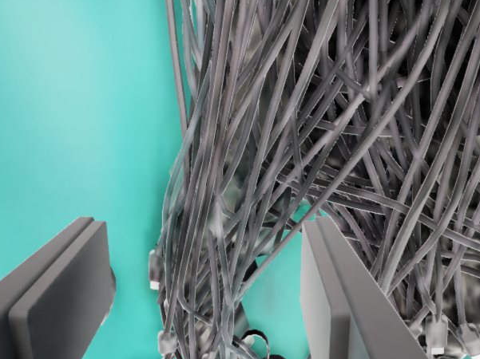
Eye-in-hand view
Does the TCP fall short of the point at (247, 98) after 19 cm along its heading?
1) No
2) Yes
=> 1)
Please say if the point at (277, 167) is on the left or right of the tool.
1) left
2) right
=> 2)
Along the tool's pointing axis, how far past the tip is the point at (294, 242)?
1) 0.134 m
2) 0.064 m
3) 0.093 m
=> 1)
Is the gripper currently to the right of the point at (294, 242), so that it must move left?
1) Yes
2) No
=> 2)
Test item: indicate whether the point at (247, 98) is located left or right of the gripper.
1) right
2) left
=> 1)
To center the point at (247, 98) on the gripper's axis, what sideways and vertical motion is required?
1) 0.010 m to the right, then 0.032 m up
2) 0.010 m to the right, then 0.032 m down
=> 1)
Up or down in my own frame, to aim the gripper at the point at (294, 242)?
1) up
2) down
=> 2)
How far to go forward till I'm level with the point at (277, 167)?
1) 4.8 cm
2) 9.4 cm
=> 2)
